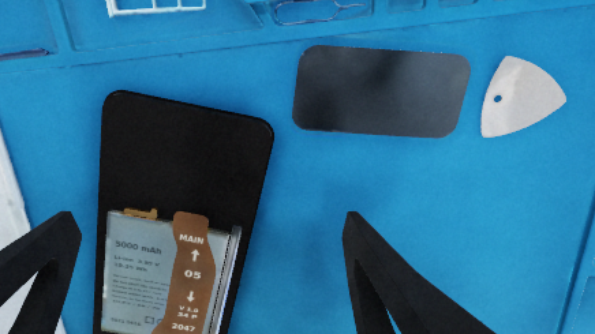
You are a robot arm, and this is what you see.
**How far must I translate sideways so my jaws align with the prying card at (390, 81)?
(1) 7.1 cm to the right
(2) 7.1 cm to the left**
1

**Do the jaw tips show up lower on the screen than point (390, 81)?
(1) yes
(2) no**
1

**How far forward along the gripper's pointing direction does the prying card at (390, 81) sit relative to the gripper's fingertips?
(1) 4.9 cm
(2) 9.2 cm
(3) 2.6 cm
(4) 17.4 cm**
1

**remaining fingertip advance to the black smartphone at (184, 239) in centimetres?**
2.5 cm

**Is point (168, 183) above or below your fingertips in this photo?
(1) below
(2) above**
2

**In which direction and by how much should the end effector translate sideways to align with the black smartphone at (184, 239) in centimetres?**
1.8 cm to the left

